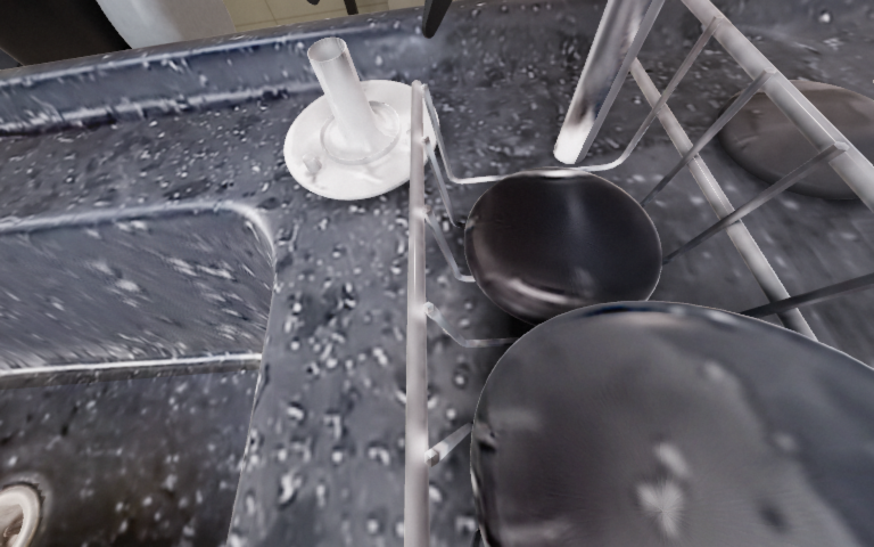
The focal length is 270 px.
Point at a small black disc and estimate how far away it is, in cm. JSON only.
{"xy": [524, 267], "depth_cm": 8.1}
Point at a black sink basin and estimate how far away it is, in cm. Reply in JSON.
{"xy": [71, 307], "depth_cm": 18.5}
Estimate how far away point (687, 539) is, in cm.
4.1
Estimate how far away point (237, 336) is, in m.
0.210
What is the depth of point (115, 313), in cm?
19.0
